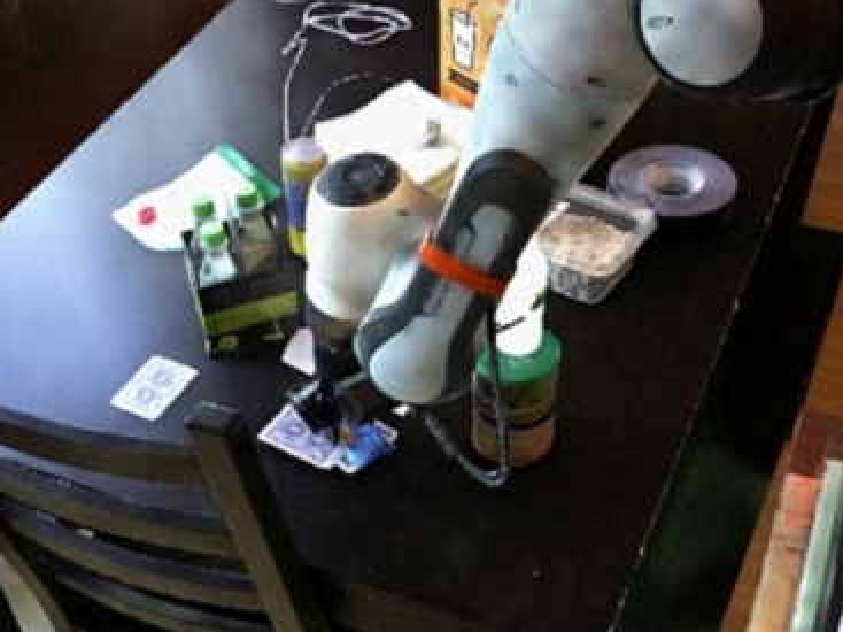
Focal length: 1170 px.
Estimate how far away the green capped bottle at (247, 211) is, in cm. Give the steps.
True span: about 7.3 cm
Endpoints: (240, 184), (257, 245)
Apparent span = sqrt((257 - 240)^2 + (245 - 184)^2) = 63 px
Distance from the camera = focal length * true span / apparent span = 1170 * 7.3 / 63 = 135.6 cm
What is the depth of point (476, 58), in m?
1.510
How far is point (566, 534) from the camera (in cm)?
116.1
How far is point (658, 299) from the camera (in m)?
1.384
